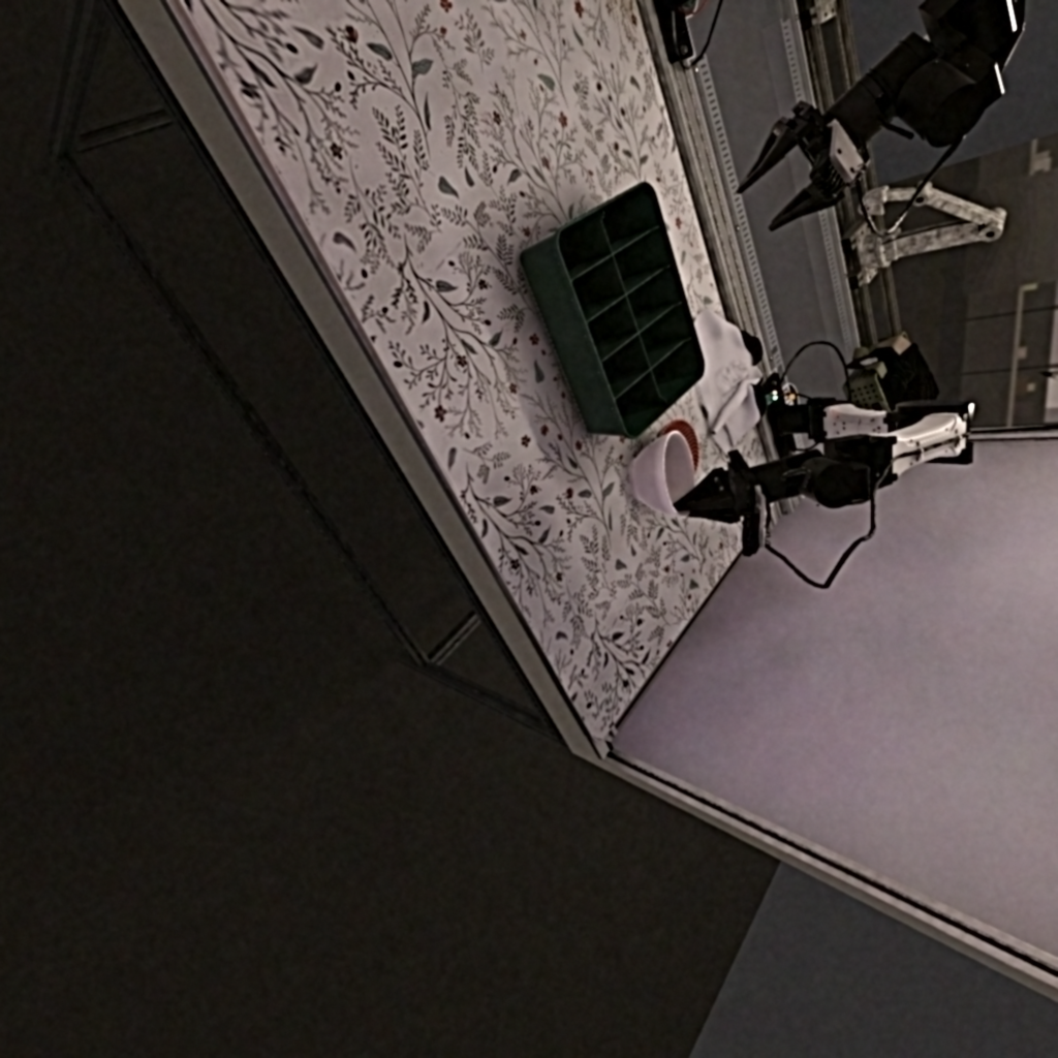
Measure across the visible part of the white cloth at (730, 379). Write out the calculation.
Actual size ≈ 23.6 cm
Edge pixels: (726, 320), (735, 442)
Size in pixels = √((735 - 726)² + (442 - 320)²) = 122 px
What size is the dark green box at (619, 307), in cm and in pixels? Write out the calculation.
Actual size ≈ 30.9 cm
Edge pixels: (582, 214), (662, 415)
Size in pixels = √((662 - 582)² + (415 - 214)²) = 216 px
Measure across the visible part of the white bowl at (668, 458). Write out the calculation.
Actual size ≈ 10.2 cm
Edge pixels: (662, 436), (662, 512)
Size in pixels = 512 - 436 = 76 px
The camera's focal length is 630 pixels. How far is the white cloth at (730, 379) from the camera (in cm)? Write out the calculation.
Depth = focal length × actual size / size in pixels = 630 × 23.6 / 122 = 121.9 cm
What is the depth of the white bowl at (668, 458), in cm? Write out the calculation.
Depth = focal length × actual size / size in pixels = 630 × 10.2 / 76 = 84.6 cm
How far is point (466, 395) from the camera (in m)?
0.816
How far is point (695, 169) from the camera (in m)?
1.114
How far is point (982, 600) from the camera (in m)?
1.051
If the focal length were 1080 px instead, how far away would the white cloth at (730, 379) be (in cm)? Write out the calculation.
Depth = focal length × actual size / size in pixels = 1080 × 23.6 / 122 = 208.9 cm
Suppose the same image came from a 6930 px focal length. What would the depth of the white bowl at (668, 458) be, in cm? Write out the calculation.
Depth = focal length × actual size / size in pixels = 6930 × 10.2 / 76 = 930.1 cm
